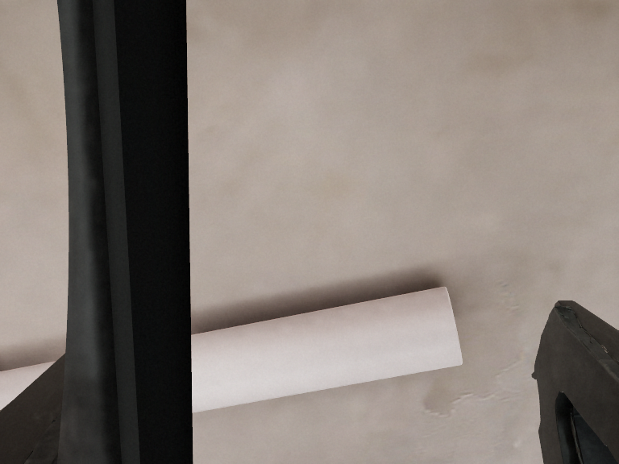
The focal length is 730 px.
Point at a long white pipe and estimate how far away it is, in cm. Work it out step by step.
Location: (297, 357)
Edges: (314, 311), (328, 388)
Span in pixels = √((328 − 314)² + (388 − 311)²) = 78 px
Physical span ≈ 3.0 cm
Depth = focal length × physical span / span in pixels = 730 × 3.0 / 78 = 28.1 cm
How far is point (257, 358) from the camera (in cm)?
28.3
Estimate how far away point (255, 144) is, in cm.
25.6
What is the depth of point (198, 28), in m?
0.23
